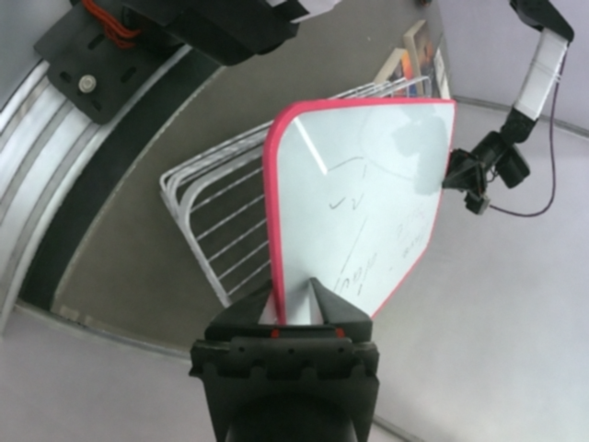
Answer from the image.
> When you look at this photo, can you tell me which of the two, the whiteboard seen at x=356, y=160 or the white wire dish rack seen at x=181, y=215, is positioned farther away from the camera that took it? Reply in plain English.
It's the whiteboard.
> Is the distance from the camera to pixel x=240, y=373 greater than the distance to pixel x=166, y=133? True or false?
false
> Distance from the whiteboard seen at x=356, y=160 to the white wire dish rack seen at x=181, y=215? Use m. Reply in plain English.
roughly 0.122 metres
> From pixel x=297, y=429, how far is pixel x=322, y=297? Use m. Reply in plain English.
Estimated: 0.080 metres.
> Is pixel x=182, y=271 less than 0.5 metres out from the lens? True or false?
true
